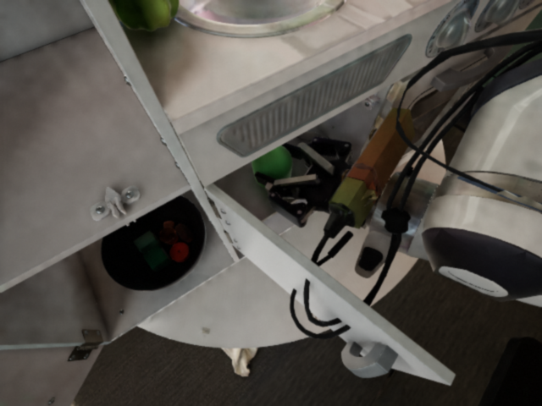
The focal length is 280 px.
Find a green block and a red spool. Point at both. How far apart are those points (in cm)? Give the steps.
Green block: at (155, 260), depth ≈ 48.9 cm
Red spool: at (177, 249), depth ≈ 50.8 cm
Gap in the image plane ≈ 3.5 cm
Depth gap = 50.8 - 48.9 = 1.9 cm
Total distance = sqrt(gap in the image plane^2 + depth gap^2) = sqrt(3.5^2 + 1.9^2) = 4.0 cm
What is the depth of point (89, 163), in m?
0.260
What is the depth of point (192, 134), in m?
0.191
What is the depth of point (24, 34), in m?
0.318
